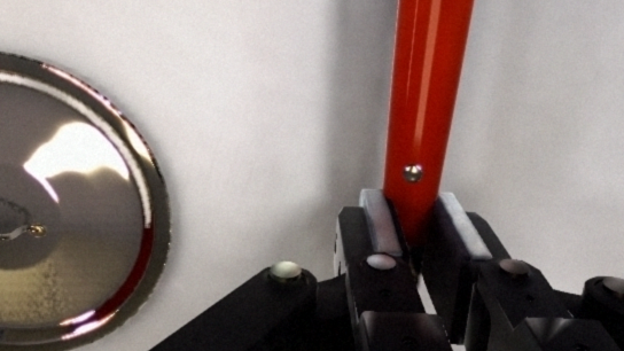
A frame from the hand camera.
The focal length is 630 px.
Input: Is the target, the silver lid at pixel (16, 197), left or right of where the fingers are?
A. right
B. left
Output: B. left
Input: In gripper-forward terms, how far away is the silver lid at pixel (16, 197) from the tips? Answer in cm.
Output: 2.0cm.
